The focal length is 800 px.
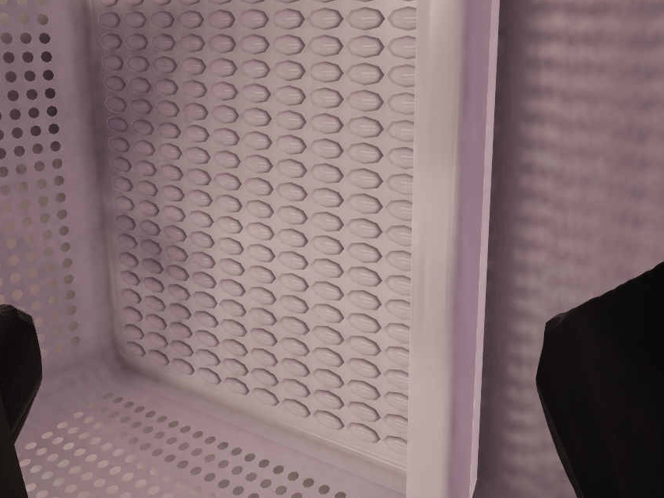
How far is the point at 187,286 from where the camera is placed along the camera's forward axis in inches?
13.76

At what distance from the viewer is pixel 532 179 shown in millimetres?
241

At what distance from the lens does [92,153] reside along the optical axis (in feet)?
1.196

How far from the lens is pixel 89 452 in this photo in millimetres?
341

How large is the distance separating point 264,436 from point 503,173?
154 millimetres

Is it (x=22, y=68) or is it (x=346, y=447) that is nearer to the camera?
(x=346, y=447)

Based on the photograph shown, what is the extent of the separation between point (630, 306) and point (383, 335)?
20.2 centimetres

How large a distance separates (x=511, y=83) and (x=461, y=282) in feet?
0.324

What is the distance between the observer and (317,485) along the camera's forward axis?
0.990 feet

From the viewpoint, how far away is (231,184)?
1.039 feet

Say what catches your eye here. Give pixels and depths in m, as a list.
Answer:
- white plastic basket [212, 95]: 0.314 m

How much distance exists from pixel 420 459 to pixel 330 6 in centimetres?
16.1

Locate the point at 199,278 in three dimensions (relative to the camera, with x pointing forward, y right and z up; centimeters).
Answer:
(34.1, -5.6, -1.3)

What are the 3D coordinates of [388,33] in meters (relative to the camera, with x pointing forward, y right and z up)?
(0.259, 0.018, 0.070)

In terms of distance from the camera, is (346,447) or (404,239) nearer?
(404,239)

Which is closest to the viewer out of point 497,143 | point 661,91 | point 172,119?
point 661,91

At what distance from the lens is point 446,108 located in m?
0.152

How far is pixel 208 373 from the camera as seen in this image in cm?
35.2
